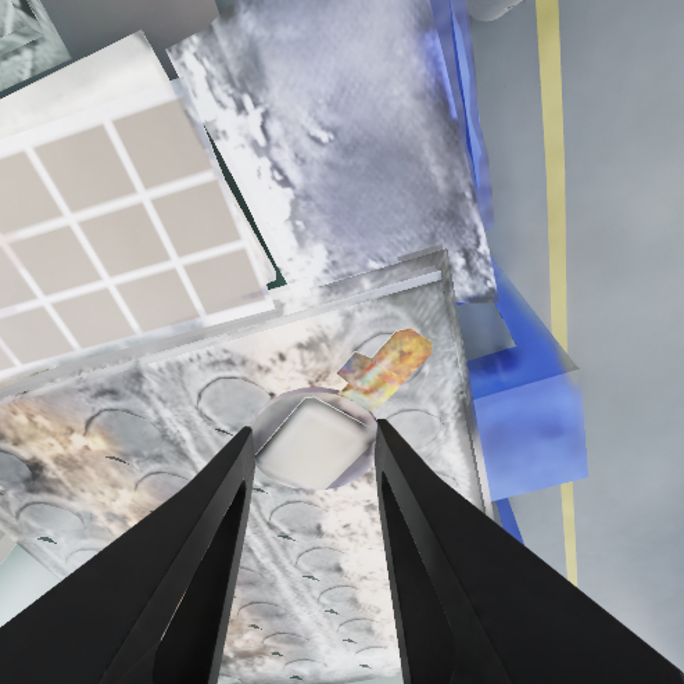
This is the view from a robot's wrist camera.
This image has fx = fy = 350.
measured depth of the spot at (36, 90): 110 mm
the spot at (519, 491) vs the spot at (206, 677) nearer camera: the spot at (206, 677)
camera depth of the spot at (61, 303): 151 mm
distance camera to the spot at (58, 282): 146 mm
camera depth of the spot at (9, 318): 154 mm
